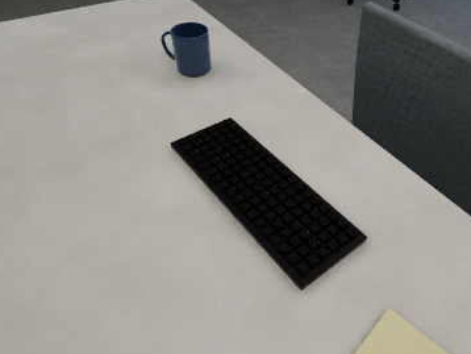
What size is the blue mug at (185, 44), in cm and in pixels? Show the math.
Physical size ≈ 12.1 cm
Edges: (183, 22), (188, 77)
Apparent size = √((188 − 183)² + (77 − 22)²) = 55 px
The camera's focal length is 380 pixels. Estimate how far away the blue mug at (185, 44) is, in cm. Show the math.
Depth = focal length × physical size / apparent size = 380 × 12.1 / 55 = 83.6 cm
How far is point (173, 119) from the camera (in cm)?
75.1
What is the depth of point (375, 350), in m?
0.45
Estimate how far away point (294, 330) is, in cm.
46.8
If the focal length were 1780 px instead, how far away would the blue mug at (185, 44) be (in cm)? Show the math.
Depth = focal length × physical size / apparent size = 1780 × 12.1 / 55 = 391.6 cm
